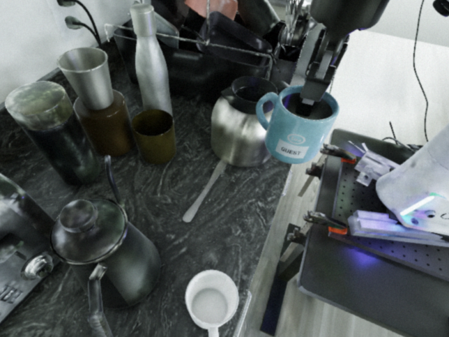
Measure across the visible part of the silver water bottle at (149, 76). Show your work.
Physical size ≈ 6.5 cm
Edge pixels: (137, 78), (167, 74)
Size in pixels = sqrt((167 - 137)^2 + (78 - 74)^2) = 30 px
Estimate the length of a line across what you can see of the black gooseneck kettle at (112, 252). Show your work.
Physical size ≈ 10.6 cm
Edge pixels: (74, 272), (144, 236)
Size in pixels = sqrt((144 - 74)^2 + (272 - 236)^2) = 79 px
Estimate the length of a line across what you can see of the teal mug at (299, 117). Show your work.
Physical size ≈ 10.7 cm
Edge pixels: (291, 86), (311, 159)
Size in pixels = sqrt((311 - 291)^2 + (159 - 86)^2) = 76 px
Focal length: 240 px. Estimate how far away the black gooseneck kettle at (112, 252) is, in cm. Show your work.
Distance = focal length * physical size / size in pixels = 240 * 10.6 / 79 = 32.2 cm
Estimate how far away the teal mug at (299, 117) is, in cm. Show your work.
Distance = focal length * physical size / size in pixels = 240 * 10.7 / 76 = 33.8 cm
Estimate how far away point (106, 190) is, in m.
0.52
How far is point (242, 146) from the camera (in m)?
0.51
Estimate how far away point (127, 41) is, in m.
0.63
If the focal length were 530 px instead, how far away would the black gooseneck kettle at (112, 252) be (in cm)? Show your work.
Distance = focal length * physical size / size in pixels = 530 * 10.6 / 79 = 71.1 cm
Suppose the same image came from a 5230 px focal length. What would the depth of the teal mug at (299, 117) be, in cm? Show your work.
Distance = focal length * physical size / size in pixels = 5230 * 10.7 / 76 = 736.3 cm
